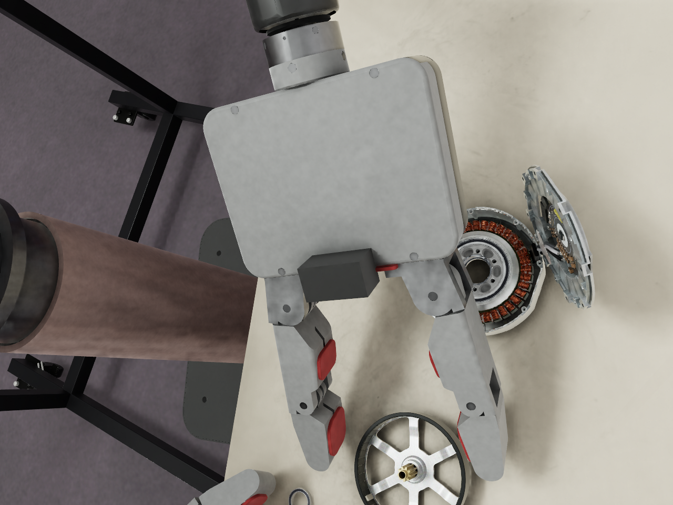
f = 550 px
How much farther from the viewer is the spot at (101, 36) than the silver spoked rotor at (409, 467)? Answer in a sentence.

I'd say 157.6 cm.

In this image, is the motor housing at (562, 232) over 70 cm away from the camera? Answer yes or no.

No

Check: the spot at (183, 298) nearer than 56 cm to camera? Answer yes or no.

No

